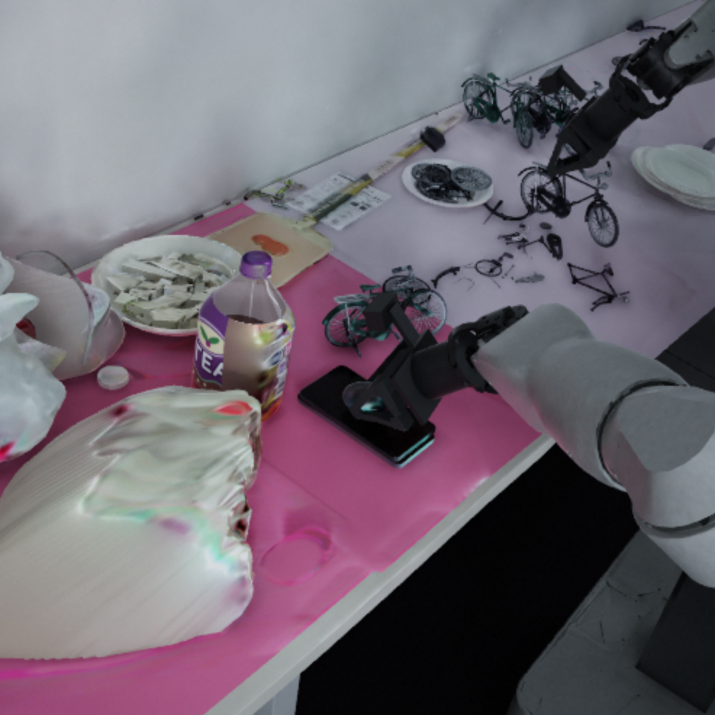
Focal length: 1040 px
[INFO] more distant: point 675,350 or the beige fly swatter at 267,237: point 675,350
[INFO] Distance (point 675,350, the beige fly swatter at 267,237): 4.9 feet
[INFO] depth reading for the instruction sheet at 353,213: 5.2 feet
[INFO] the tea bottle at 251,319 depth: 3.7 feet
